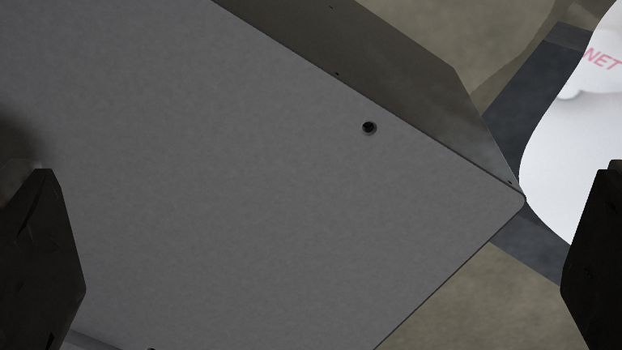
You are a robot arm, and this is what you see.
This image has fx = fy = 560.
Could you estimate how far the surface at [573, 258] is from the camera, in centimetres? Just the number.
8.7
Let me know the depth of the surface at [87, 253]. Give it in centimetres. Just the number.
47.7
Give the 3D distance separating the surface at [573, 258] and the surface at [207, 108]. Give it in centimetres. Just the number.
34.3
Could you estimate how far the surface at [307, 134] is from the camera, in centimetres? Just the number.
41.5
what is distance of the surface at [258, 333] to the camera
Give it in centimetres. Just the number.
52.7
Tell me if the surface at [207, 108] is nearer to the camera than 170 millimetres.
Nope.
